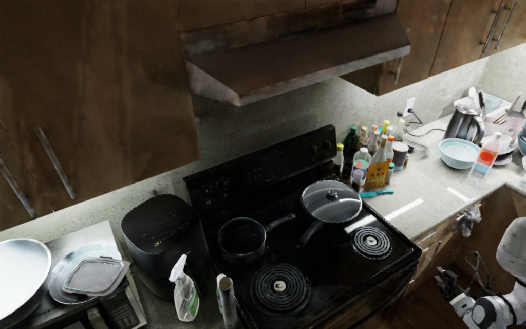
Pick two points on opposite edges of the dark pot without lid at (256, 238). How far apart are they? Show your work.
True size ≈ 15.8 cm
Edge pixels: (255, 220), (259, 259)
Apparent size = sqrt((259 - 255)^2 + (259 - 220)^2) = 39 px
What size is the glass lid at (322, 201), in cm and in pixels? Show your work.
True size ≈ 26.7 cm
Edge pixels: (301, 201), (361, 201)
Apparent size = 361 - 301 = 60 px
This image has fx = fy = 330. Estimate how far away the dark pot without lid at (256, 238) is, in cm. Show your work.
Distance = focal length * true size / apparent size = 330 * 15.8 / 39 = 133.7 cm
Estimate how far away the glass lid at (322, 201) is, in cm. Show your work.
Distance = focal length * true size / apparent size = 330 * 26.7 / 60 = 146.8 cm
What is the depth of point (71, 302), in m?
0.962
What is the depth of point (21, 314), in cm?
85.8
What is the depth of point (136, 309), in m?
1.091
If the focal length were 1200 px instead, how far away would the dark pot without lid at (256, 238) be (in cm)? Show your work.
Distance = focal length * true size / apparent size = 1200 * 15.8 / 39 = 486.2 cm
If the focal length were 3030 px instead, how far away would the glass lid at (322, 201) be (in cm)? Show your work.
Distance = focal length * true size / apparent size = 3030 * 26.7 / 60 = 1348.3 cm
